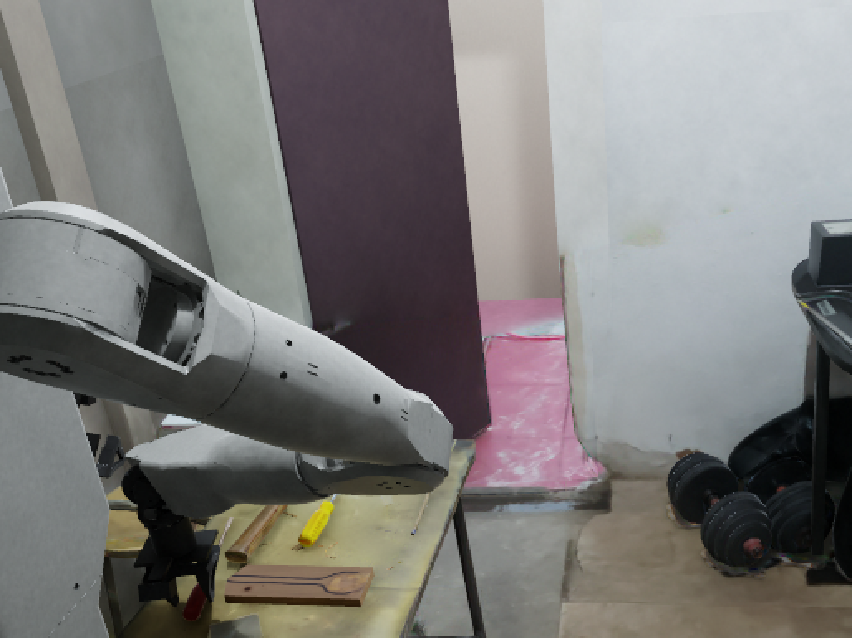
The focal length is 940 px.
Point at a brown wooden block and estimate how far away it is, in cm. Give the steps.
Position in the image: (297, 587)
Edges: (227, 583), (369, 587)
Size in the image = sqrt((369 - 227)^2 + (587 - 583)^2) = 142 px
True size ≈ 22.1 cm
Distance = focal length * true size / size in the image = 940 * 22.1 / 142 = 146.3 cm
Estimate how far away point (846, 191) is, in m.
2.407
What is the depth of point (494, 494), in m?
2.888
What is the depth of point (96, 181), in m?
2.109
